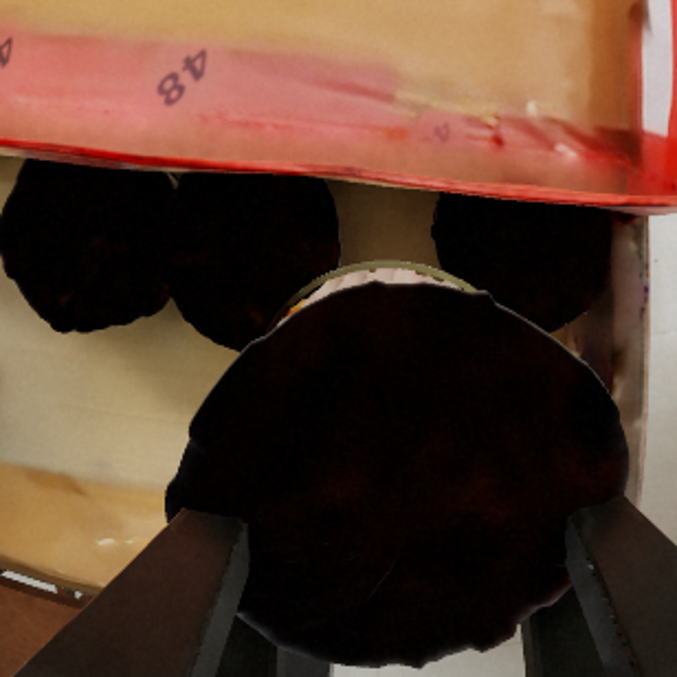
Please report the distance between the lens and pixel (205, 427). In centimeters, please. Return JSON. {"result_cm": 7.1}
I want to know how far pixel (264, 183) is from the camera. In centimeters, please. Return JSON. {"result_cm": 17.2}
What's the range from the camera to pixel (572, 229)? In centimeters, please. Return JSON. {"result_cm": 16.8}
Check whether pixel (412, 387) lies at a greater depth than pixel (541, 104). Return JSON. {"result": false}
